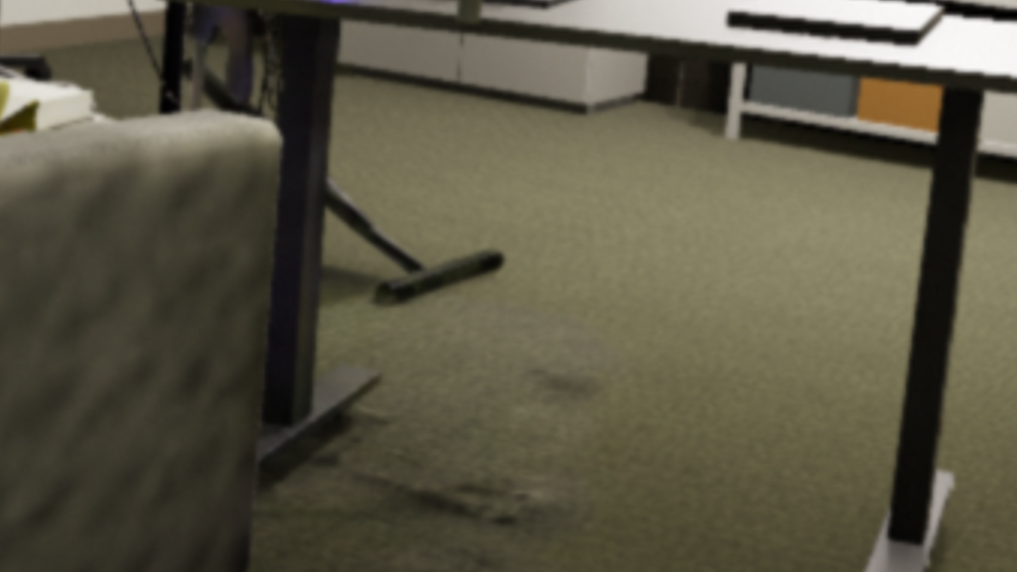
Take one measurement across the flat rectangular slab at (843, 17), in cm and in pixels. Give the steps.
True size ≈ 26.7 cm
Opposite edges: (734, 7), (935, 27)
Size in pixels = √((935 - 734)² + (27 - 7)²) = 202 px
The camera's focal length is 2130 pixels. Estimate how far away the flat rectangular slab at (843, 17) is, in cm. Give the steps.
Distance = focal length × true size / size in pixels = 2130 × 26.7 / 202 = 281.5 cm
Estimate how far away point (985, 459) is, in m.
3.53
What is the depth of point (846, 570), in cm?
296.5
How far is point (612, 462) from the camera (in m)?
3.33
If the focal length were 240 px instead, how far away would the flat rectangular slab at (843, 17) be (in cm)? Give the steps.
Distance = focal length × true size / size in pixels = 240 × 26.7 / 202 = 31.7 cm
